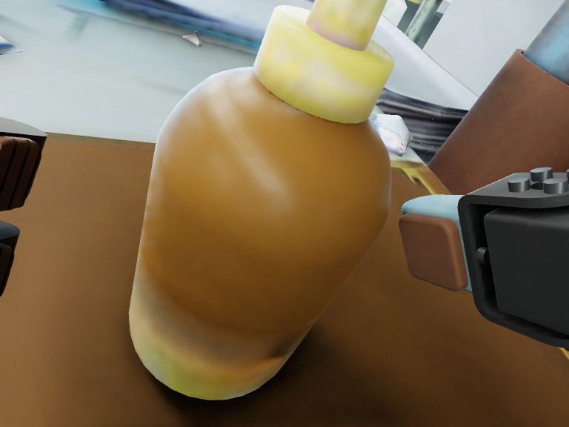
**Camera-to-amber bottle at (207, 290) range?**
Around 9.3 centimetres.

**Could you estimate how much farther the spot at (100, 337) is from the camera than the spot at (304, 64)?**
That's about 6.7 centimetres.

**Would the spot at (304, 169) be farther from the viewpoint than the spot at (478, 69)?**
No

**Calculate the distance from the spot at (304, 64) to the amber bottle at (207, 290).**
About 5.7 centimetres apart.

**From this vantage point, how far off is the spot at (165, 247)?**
I'd say 9.5 centimetres.

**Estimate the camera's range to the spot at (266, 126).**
8.0 centimetres or so.

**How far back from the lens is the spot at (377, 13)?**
Somewhere near 7.7 centimetres.

